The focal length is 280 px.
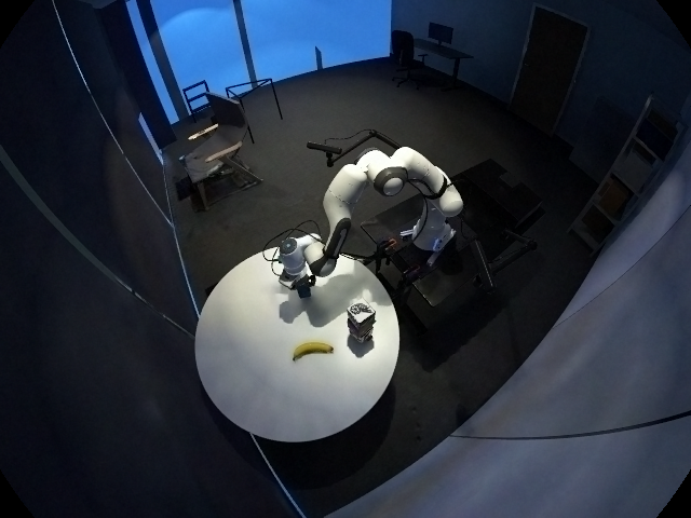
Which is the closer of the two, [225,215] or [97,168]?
[97,168]

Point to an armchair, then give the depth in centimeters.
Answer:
[209, 159], 236.2 centimeters

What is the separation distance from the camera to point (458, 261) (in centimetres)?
134.9

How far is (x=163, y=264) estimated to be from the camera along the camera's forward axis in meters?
1.82

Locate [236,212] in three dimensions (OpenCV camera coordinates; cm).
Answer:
(-112.2, -48.5, 270.8)

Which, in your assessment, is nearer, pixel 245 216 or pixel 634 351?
pixel 634 351

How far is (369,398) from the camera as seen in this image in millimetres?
1053

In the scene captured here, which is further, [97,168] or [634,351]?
[97,168]

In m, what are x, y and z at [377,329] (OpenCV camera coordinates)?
(0.143, 0.318, 1.223)

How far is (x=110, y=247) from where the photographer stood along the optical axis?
3.515 ft

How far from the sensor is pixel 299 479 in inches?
54.86

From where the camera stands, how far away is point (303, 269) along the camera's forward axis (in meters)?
1.09

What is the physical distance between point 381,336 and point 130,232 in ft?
5.36

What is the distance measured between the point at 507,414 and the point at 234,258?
7.756 ft

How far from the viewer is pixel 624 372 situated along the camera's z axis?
19.00 inches

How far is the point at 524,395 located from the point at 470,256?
816 mm

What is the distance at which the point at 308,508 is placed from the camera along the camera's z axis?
1.27 m

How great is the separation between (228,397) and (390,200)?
225.5 cm
